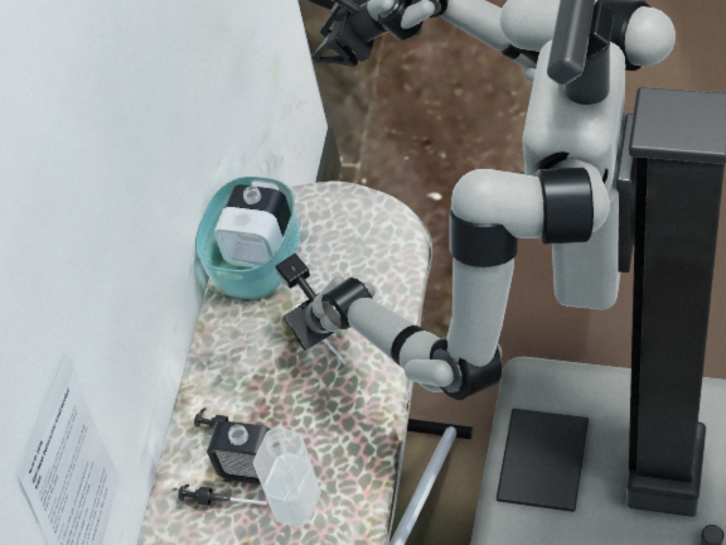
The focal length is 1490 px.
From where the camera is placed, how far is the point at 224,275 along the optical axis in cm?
263.3

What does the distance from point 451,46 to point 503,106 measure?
0.244 m

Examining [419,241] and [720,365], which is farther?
[720,365]

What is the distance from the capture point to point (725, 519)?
2749 millimetres

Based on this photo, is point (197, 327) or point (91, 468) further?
point (197, 327)

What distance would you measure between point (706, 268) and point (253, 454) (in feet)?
2.407

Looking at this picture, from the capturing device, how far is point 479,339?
1981 mm

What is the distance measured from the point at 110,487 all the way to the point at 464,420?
1106mm

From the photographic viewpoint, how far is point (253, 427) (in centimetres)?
231.7

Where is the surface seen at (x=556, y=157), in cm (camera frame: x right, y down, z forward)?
(24.8, -14.8, 192.2)

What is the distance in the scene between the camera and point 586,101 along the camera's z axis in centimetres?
193.1

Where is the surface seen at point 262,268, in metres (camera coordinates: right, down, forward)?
(-0.169, -0.007, 2.520)

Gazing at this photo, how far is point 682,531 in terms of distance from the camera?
107.81 inches

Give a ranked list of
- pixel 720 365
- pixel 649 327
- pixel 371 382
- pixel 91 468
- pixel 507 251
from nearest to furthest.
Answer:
1. pixel 507 251
2. pixel 91 468
3. pixel 649 327
4. pixel 371 382
5. pixel 720 365

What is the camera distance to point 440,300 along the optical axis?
10.919 feet

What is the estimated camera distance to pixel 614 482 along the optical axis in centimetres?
281.1

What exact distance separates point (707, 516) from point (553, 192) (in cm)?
110.7
